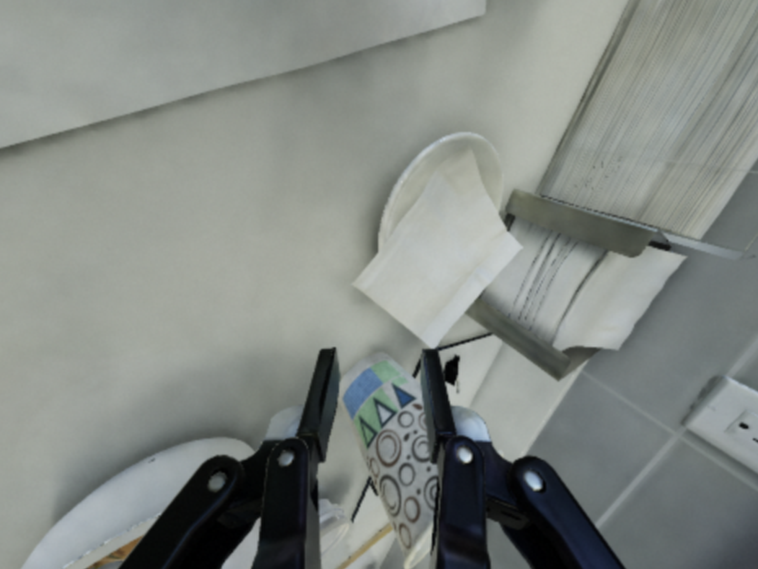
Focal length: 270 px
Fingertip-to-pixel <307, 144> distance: 10.9 cm.
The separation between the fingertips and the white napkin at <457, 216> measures 12.9 cm.
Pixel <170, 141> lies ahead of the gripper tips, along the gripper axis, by 2.9 cm.
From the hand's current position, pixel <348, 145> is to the left.
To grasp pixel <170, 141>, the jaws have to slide left.
